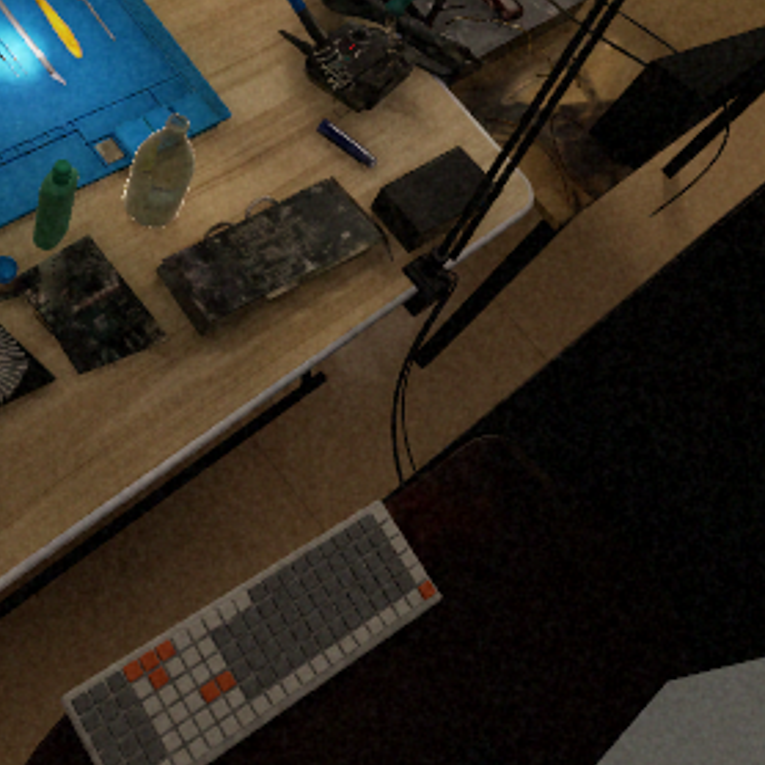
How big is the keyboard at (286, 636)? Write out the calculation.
True span: about 40.3 cm
Endpoints: (91, 760), (415, 555)
Span in the image = sqrt((415 - 91)^2 + (760 - 555)^2) = 383 px
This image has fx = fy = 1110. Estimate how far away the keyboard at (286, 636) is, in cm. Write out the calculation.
Depth = focal length * true span / span in the image = 1110 * 40.3 / 383 = 116.8 cm
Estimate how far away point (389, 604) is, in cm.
123.5
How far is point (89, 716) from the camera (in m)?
1.09
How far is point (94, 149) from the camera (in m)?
1.29
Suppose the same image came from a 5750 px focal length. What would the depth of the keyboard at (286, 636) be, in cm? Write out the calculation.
Depth = focal length * true span / span in the image = 5750 * 40.3 / 383 = 605.0 cm
